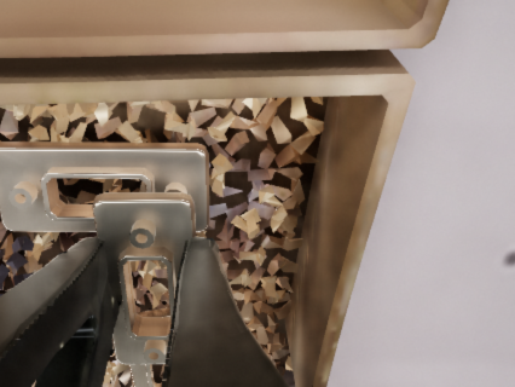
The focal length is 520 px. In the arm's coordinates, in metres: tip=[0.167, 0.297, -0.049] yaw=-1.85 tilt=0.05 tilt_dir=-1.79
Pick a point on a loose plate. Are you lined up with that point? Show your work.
Loose plate: pixel (184, 166)
Spot straight below the gripper: (156, 220)
Gap right in the image ≈ 0.007 m
Gap up in the image ≈ 0.018 m
Image right, in the arm's axes = (cos(yaw), sin(yaw)) = (cos(-1.85), sin(-1.85)) = (-0.276, -0.961)
Image up, in the arm's axes = (-sin(yaw), cos(yaw)) = (0.961, -0.276)
Move = gap right * image right + gap up * image up = 0.007 * (-0.276, -0.961) + 0.018 * (0.961, -0.276) = (0.015, -0.012) m
Target = tip + move = (0.167, 0.297) + (0.015, -0.012) = (0.182, 0.285) m
Length of the move = sqrt(0.015^2 + (-0.012)^2) = 0.019 m
Lined up (within 0.02 m)? 0.019 < 0.02, so yes
